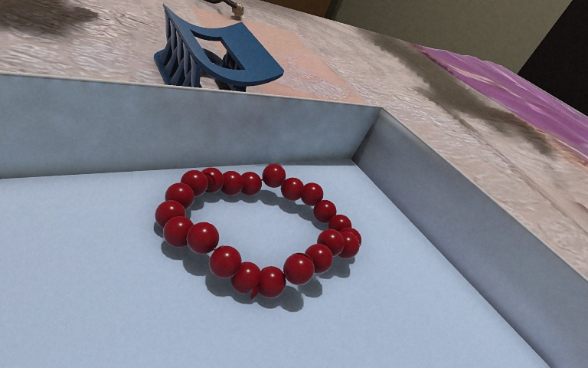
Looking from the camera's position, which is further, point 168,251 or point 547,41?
point 547,41

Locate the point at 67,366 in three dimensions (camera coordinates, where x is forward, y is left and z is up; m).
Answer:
(0.086, 0.051, -0.041)

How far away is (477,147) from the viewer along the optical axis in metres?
0.29

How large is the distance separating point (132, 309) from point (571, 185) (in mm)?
377

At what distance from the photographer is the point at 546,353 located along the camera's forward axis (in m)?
0.15

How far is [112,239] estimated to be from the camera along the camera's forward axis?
11.6 centimetres

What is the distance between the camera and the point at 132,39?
0.24m

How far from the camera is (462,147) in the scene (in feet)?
0.95

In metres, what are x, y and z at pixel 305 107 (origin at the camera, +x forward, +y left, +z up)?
(0.174, -0.005, 0.035)

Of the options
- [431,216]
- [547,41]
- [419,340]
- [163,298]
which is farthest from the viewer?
[547,41]

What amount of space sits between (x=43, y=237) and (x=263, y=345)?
0.07 metres

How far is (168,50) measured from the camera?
212 mm

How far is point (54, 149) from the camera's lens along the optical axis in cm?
12.3

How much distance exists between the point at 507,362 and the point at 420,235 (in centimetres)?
6.1

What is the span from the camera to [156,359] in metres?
0.09

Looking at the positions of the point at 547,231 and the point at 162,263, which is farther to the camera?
the point at 547,231
